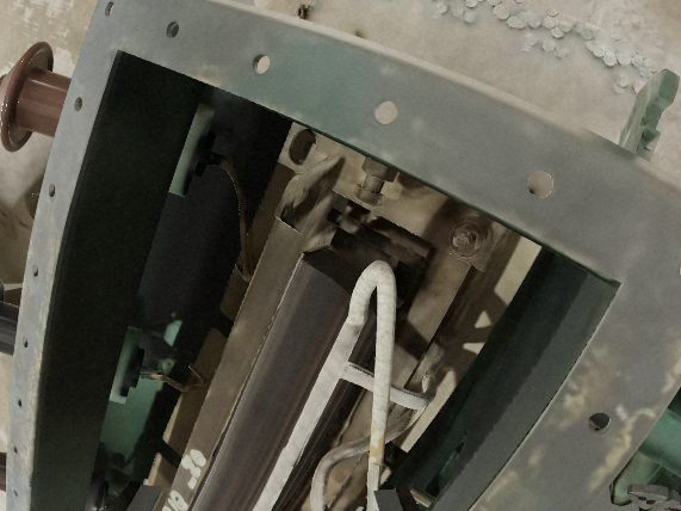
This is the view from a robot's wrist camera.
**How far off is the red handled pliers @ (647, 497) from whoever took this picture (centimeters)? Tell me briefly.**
About 36.2 cm from the camera.

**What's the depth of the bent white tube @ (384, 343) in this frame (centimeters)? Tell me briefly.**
Approximately 30.1 cm.

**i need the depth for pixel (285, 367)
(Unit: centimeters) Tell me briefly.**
38.9 cm, roughly.

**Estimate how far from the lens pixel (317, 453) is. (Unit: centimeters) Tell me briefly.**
The camera is 42.8 cm from pixel (317, 453).

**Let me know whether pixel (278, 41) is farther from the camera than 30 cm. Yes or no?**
No.

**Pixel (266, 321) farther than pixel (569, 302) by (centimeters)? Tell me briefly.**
About 17.2 cm.

